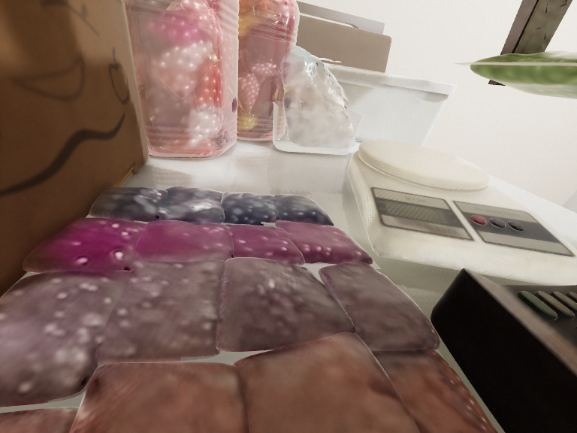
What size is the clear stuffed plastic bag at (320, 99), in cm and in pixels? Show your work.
True size: about 14.2 cm
Opposite edges: (307, 152), (328, 69)
Size in pixels = sqrt((328 - 307)^2 + (152 - 69)^2) = 86 px
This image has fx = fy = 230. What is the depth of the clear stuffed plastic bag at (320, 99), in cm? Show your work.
Depth = focal length * true size / size in pixels = 230 * 14.2 / 86 = 38.0 cm
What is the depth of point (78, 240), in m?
0.121
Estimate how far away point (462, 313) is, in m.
0.110
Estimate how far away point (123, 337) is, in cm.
8.7
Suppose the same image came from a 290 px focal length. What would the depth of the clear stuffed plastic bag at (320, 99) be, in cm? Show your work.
Depth = focal length * true size / size in pixels = 290 * 14.2 / 86 = 47.9 cm
